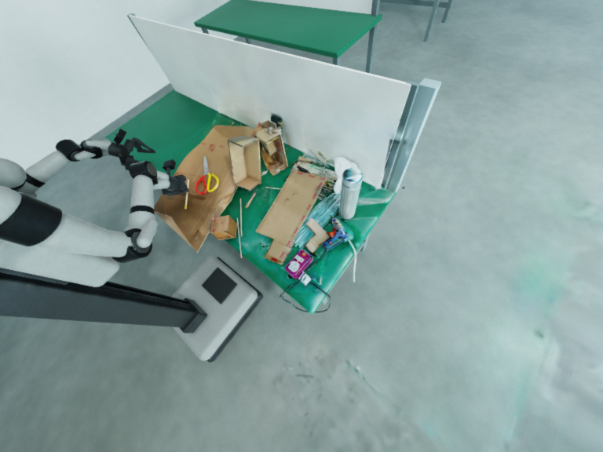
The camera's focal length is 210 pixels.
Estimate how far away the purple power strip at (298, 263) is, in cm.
77.0
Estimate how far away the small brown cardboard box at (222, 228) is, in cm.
86.6
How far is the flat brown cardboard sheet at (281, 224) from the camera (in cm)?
93.5
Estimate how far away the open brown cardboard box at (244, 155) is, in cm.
89.9
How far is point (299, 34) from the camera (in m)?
1.700
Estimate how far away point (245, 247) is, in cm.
87.8
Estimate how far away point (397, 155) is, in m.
0.743
